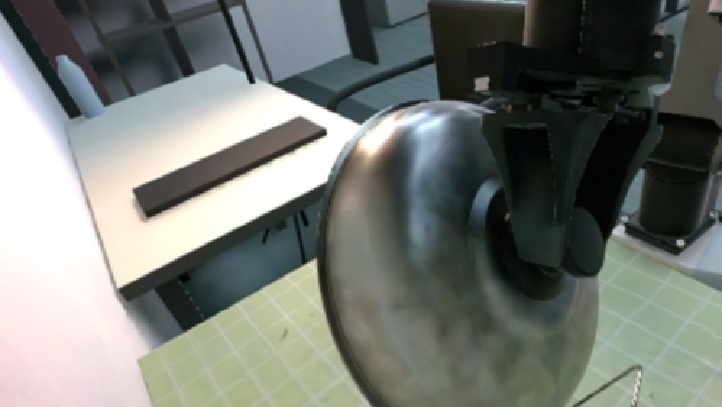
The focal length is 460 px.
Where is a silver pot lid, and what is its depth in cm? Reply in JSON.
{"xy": [401, 213], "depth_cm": 21.6}
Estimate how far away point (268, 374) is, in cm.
56.9
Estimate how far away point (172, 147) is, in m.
1.233
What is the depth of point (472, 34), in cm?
139.2
